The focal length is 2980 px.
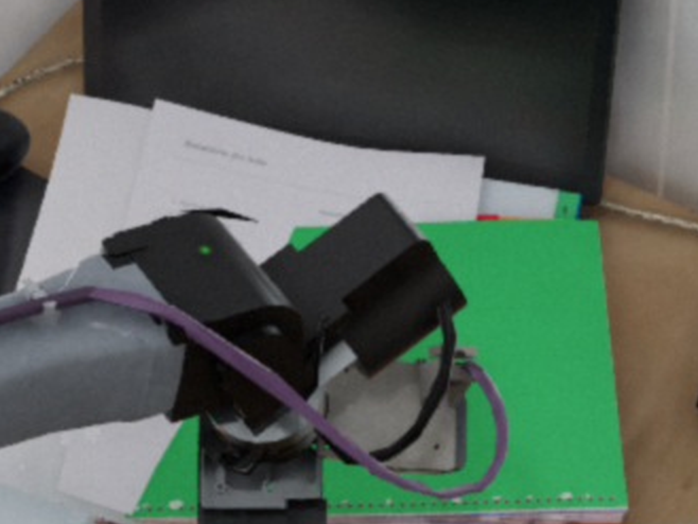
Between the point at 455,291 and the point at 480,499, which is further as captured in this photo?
the point at 480,499

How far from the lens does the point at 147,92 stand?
189.6 cm

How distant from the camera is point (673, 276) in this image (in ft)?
6.055

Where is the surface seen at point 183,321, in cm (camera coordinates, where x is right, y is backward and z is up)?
(-7.0, -126.5, -2.5)

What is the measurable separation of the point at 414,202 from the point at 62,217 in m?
0.215

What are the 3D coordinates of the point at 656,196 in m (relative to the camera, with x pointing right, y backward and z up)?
(0.196, -1.892, 0.042)

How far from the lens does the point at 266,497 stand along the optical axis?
1.458 metres

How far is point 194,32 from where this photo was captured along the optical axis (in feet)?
6.112

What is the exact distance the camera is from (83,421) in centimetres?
127.9

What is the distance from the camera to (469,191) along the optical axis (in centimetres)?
183.4

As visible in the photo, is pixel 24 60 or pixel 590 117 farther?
pixel 24 60

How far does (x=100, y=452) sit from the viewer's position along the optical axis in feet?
5.562

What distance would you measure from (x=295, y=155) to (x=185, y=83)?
93 mm

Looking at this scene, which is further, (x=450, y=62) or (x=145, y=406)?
(x=450, y=62)

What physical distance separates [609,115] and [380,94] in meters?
0.144

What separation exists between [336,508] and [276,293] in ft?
1.325

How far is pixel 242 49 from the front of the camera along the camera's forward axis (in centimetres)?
186.1

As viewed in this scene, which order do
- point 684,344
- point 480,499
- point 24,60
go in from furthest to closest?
point 24,60 > point 684,344 > point 480,499

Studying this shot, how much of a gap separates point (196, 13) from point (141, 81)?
0.066 meters

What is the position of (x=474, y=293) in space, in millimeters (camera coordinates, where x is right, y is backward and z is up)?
(75, -1783, -19)

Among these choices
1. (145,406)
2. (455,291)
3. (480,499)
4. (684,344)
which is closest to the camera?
(145,406)

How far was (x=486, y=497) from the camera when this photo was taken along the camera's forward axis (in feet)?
5.546

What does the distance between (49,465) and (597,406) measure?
1.042ft
